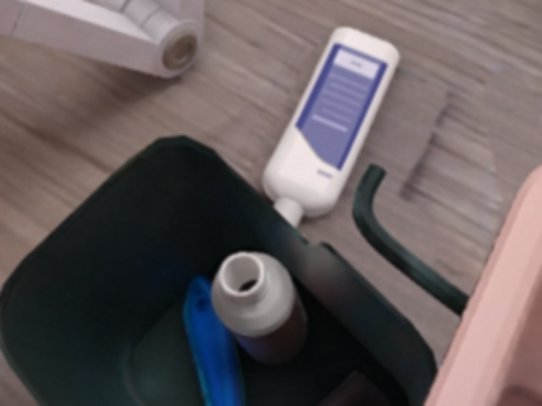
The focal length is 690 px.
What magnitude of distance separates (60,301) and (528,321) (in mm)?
203

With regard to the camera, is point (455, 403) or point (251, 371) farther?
point (251, 371)

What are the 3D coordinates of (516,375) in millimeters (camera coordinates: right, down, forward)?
(122, 87, 347)

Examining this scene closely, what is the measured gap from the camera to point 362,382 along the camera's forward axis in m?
0.345

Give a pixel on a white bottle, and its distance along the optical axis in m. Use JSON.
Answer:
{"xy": [314, 160], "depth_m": 0.416}

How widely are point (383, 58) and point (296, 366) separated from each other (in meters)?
0.200

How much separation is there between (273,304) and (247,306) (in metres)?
0.012

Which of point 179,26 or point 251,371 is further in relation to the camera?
point 179,26

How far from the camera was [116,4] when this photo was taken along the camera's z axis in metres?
0.461

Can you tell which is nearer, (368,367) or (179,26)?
(368,367)

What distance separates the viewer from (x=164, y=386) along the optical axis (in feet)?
1.265

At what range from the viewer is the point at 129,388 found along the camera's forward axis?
376mm

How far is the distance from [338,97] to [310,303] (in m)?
0.129

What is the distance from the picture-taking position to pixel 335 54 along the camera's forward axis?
444mm

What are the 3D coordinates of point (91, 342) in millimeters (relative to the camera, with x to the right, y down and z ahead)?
(-93, 72, 346)

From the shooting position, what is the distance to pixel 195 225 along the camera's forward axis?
367mm

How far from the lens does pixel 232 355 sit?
378 mm

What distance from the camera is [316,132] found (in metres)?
0.423
